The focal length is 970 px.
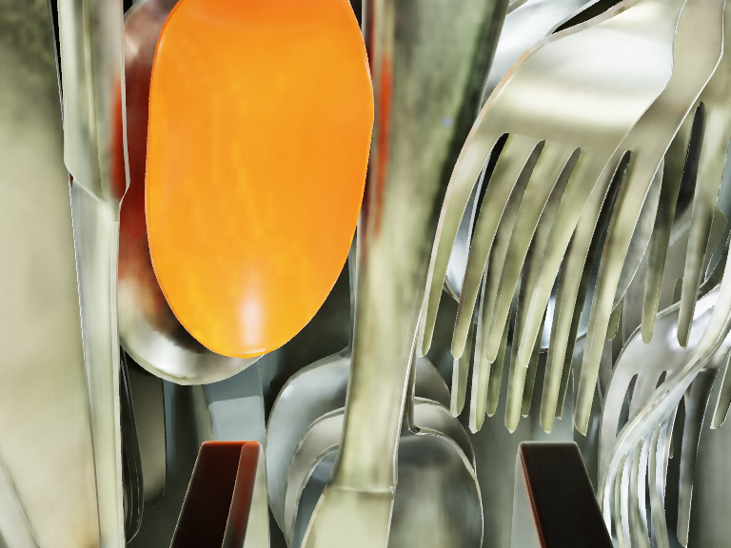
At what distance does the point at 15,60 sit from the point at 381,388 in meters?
0.078

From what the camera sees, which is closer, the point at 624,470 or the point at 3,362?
the point at 3,362

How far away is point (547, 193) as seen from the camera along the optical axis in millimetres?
154

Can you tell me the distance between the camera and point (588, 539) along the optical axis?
94 millimetres

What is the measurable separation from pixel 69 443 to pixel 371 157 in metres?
0.076

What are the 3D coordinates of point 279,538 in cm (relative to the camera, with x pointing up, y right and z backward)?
(-6.4, -2.1, -23.7)

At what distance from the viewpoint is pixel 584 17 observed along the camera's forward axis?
144 millimetres

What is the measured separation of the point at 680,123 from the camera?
6.24 inches

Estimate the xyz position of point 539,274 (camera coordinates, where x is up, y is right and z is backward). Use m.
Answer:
(0.000, 0.029, -0.160)

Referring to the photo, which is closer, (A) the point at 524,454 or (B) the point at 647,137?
(A) the point at 524,454

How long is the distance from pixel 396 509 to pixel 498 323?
0.237 feet

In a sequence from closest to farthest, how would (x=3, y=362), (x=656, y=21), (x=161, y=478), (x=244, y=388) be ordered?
(x=656, y=21), (x=3, y=362), (x=244, y=388), (x=161, y=478)

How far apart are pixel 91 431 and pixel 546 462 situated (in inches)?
3.80

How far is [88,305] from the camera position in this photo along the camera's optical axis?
0.157 meters

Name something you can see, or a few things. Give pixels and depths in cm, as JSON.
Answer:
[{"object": "orange spoon", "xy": [261, 127], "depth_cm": 14.3}, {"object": "metal fork", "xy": [552, 84], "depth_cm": 13.9}]

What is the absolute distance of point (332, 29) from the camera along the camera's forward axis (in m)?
0.136

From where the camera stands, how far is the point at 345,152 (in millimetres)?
143

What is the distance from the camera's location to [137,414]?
0.198 meters
